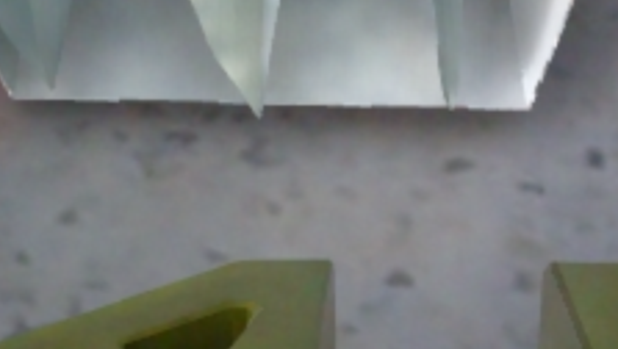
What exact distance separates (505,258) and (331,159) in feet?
0.068

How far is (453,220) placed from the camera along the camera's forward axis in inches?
6.46

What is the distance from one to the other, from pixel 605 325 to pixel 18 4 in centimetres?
9.8

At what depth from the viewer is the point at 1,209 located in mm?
160

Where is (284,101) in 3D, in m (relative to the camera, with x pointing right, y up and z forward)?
(-0.003, 0.008, 0.166)

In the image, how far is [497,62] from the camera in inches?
6.75

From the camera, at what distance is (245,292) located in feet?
0.258

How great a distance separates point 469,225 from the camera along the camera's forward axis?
16.4 centimetres

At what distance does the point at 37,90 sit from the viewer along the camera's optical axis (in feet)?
0.538

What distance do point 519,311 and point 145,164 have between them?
0.040m

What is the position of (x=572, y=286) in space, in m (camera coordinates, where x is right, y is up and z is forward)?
(0.013, -0.005, 0.078)

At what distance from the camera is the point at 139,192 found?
16.2 cm

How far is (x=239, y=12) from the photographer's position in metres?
0.164

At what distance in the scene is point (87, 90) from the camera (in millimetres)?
165

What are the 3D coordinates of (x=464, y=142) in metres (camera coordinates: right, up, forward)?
(0.016, 0.003, 0.169)
